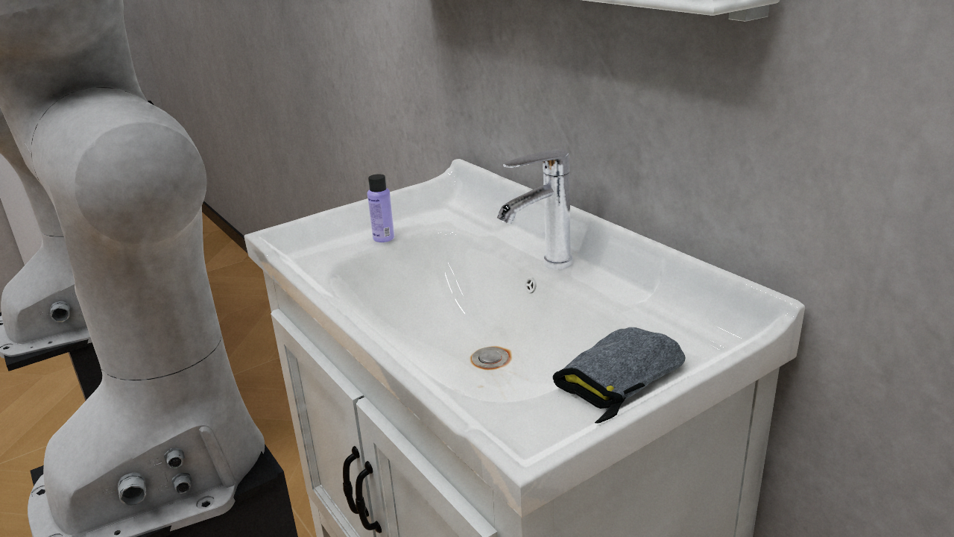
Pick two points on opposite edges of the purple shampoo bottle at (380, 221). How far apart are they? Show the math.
True size: about 9.4 cm
Endpoints: (378, 192), (383, 242)
Size in pixels = sqrt((383 - 378)^2 + (242 - 192)^2) = 50 px
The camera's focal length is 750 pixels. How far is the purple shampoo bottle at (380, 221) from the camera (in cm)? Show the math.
Distance = focal length * true size / size in pixels = 750 * 9.4 / 50 = 141.0 cm
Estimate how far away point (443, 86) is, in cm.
151.8
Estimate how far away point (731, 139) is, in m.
0.984
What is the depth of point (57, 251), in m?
0.995
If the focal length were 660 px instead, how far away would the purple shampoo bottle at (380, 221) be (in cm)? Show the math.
Distance = focal length * true size / size in pixels = 660 * 9.4 / 50 = 124.1 cm
